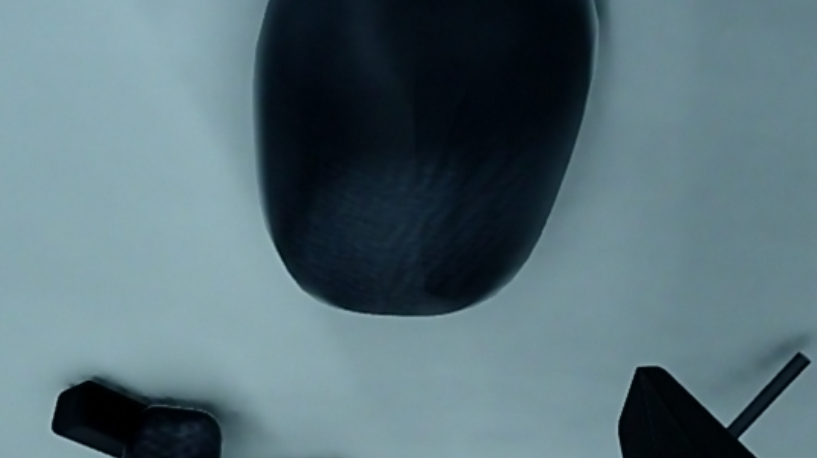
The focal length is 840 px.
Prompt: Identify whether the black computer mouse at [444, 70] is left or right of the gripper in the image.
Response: right

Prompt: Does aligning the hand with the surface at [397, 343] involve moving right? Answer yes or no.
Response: yes

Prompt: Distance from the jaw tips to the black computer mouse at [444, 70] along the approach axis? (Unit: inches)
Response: 1.4 inches

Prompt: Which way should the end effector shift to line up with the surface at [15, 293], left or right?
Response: left

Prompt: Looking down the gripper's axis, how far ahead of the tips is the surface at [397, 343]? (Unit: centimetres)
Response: 8.3 centimetres

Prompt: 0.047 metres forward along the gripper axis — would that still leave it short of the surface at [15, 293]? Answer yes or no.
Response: yes

